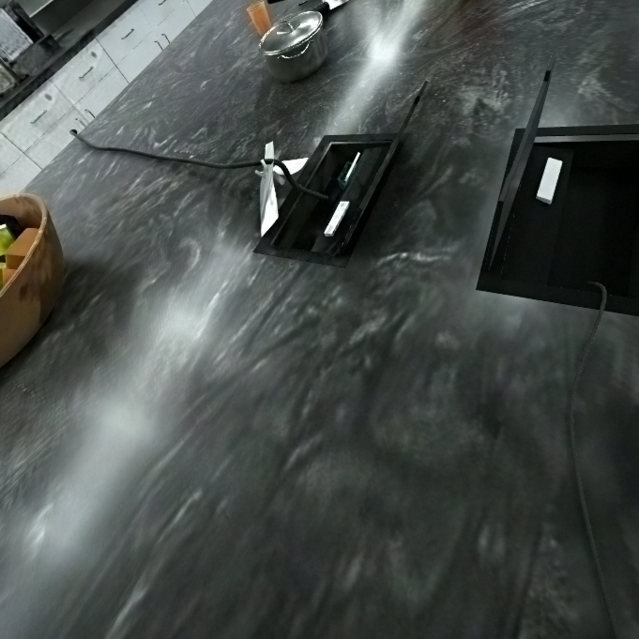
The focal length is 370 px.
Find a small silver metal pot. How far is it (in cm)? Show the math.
Pixel: (288, 60)
Opposite edges: (269, 69), (325, 42)
Size in pixels = sqrt((325 - 269)^2 + (69 - 42)^2) = 62 px
Real size ≈ 11.0 cm
Distance from the camera = focal length * real size / size in pixels = 370 * 11.0 / 62 = 65.6 cm
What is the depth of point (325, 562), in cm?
26.1
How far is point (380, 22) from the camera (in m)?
0.69
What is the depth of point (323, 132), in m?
0.55
